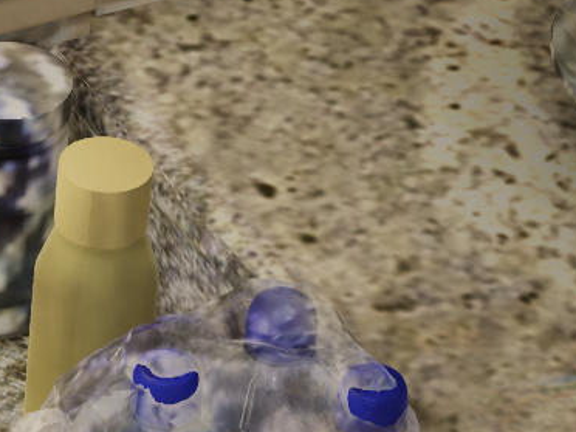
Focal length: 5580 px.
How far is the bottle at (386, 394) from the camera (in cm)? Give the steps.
Physical size: about 2.7 cm
Opposite edges: (357, 417), (405, 380)
Apparent size = sqrt((405 - 357)^2 + (417 - 380)^2) = 61 px
Distance from the camera = focal length * physical size / apparent size = 5580 * 2.7 / 61 = 247.0 cm
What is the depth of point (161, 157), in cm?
263.2
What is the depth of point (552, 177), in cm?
263.6
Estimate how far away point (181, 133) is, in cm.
264.7
